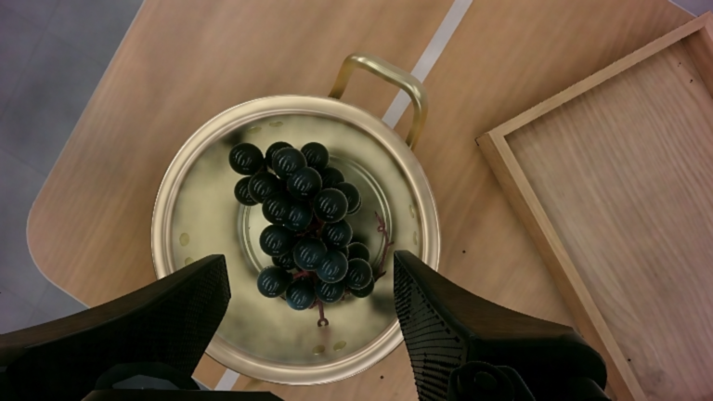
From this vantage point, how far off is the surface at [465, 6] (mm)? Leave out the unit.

217

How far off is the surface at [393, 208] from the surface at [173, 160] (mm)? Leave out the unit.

148

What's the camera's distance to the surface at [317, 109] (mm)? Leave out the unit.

158

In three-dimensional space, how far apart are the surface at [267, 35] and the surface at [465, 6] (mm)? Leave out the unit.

155

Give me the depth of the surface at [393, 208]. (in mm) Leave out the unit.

221

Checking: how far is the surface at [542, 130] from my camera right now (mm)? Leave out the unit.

207

